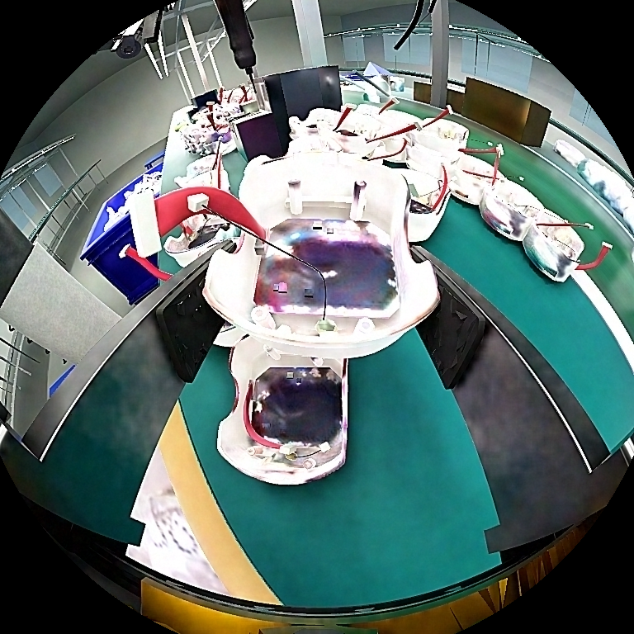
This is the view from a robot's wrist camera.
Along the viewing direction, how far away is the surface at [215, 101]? 34.4 inches.
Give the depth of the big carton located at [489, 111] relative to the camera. 14.5 inches.
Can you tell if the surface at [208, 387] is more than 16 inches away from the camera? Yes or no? No.
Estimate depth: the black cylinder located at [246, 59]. 8.0 inches.
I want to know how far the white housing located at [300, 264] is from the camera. 3.7 inches.
